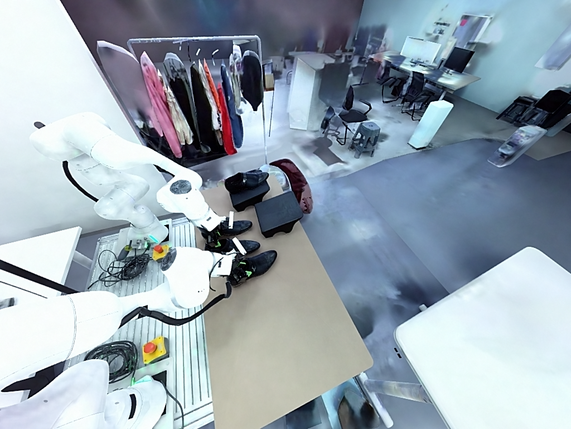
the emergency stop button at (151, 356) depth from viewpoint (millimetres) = 792
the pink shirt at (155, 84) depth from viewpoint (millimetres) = 1371
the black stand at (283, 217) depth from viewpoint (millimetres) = 1062
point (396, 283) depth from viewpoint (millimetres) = 1849
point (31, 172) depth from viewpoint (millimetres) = 1529
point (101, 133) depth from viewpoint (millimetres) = 616
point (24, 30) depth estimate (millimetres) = 1048
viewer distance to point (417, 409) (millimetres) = 1302
